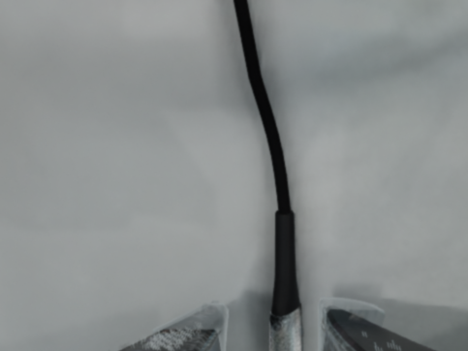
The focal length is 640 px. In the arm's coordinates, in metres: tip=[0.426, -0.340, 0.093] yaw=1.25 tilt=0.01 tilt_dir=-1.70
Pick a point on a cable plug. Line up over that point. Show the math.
Cable plug: pixel (289, 330)
Spot straight below the gripper: (272, 250)
Gap right in the picture ≈ 0.004 m
Gap up in the picture ≈ -0.016 m
Picture right, in the arm's axes = (cos(yaw), sin(yaw)) = (cos(1.25), sin(1.25)) = (0.315, 0.949)
Picture up, in the arm's axes = (-sin(yaw), cos(yaw)) = (-0.949, 0.315)
Move = gap right × picture right + gap up × picture up = 0.004 × (0.315, 0.949) + (-0.016) × (-0.949, 0.315) = (0.016, -0.001) m
New position = tip + move = (0.426, -0.340) + (0.016, -0.001) = (0.442, -0.341) m
Distance to move = √(0.016² + (-0.001)²) = 0.016 m
Lined up before the move (within 0.02 m)? 0.016 < 0.02, so yes
